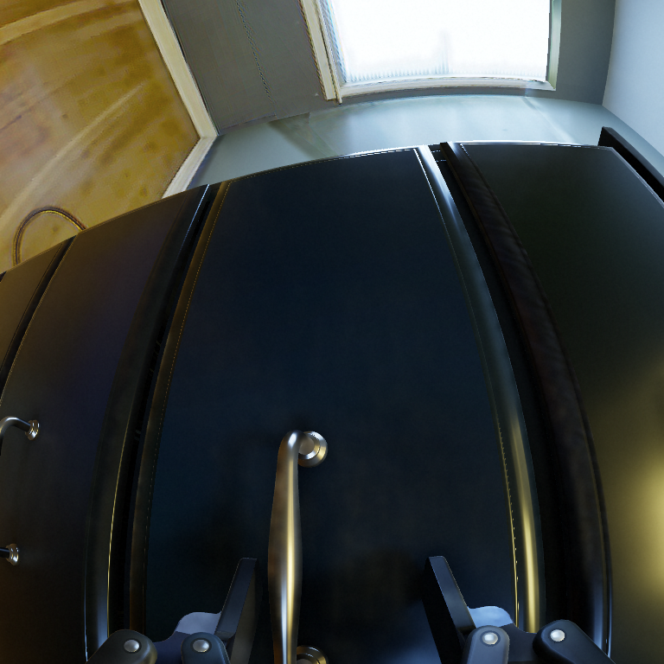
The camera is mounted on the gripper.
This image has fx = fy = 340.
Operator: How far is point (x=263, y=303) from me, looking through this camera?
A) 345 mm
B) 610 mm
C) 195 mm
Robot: C
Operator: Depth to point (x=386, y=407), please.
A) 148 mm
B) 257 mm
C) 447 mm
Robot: A
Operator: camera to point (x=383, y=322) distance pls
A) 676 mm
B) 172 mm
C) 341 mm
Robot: B
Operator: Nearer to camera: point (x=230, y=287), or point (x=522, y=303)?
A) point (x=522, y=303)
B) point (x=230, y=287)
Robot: A
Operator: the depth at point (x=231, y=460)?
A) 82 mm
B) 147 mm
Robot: B
